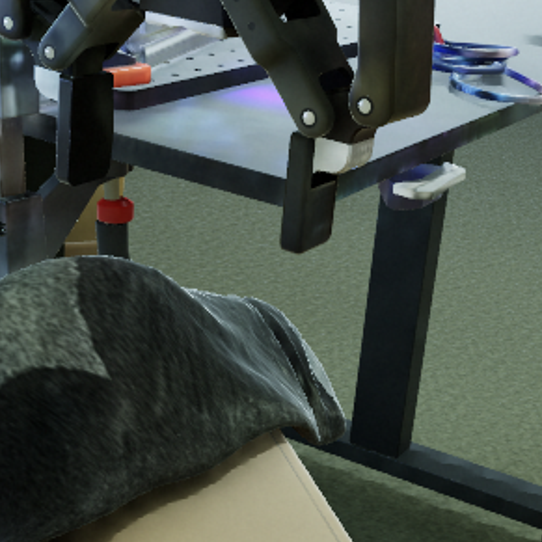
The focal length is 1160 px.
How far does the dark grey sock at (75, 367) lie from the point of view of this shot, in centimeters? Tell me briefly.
Looks like 37.2 centimeters.

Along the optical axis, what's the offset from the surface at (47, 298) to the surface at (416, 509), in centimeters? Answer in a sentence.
Depth difference is 133.8 centimeters.

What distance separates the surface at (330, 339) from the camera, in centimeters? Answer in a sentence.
The depth is 227.0 centimeters.

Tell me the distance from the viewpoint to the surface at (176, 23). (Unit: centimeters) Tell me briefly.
About 36.1 centimeters.

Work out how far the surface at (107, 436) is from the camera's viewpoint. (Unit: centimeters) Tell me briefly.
36.7 centimeters.

